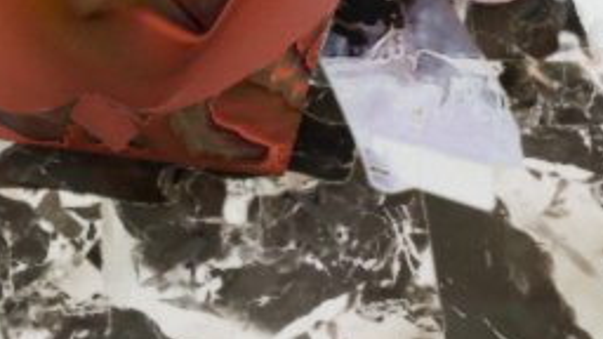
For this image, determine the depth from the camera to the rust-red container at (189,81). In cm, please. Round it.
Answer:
About 44cm
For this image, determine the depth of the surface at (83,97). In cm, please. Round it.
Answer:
About 41cm
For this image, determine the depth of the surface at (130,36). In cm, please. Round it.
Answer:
About 46cm
